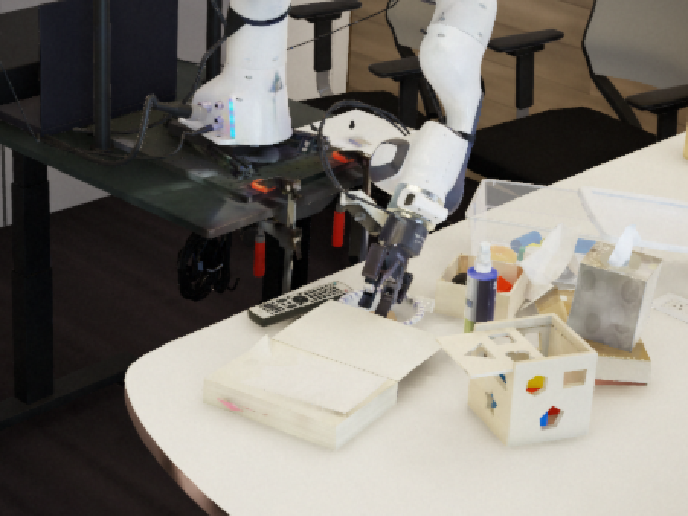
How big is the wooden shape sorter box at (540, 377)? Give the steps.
Real span ≈ 21.0 cm
Endpoints: (468, 389), (596, 368)
Span in the image = √((596 - 468)² + (389 - 368)²) = 130 px
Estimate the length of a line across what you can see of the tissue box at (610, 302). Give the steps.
Real span ≈ 13.3 cm
Endpoints: (601, 343), (620, 265)
Span in the image = √((620 - 601)² + (343 - 265)²) = 80 px
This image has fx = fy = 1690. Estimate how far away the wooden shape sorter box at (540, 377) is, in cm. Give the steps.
Depth = focal length × real span / span in the image = 1690 × 21.0 / 130 = 273.0 cm
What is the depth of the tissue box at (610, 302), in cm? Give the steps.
Depth = focal length × real span / span in the image = 1690 × 13.3 / 80 = 281.0 cm
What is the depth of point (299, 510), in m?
2.370
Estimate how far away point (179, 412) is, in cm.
260.6
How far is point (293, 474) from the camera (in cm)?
245.6
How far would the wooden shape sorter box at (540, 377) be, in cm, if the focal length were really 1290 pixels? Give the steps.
Depth = focal length × real span / span in the image = 1290 × 21.0 / 130 = 208.4 cm
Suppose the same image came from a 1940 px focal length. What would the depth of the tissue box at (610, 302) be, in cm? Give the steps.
Depth = focal length × real span / span in the image = 1940 × 13.3 / 80 = 322.5 cm
